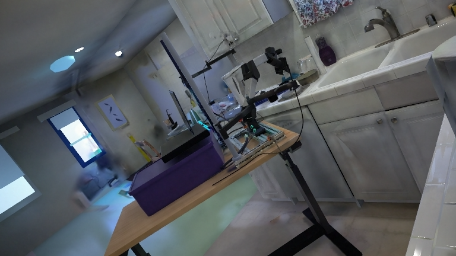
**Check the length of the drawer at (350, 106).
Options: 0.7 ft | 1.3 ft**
1.3 ft

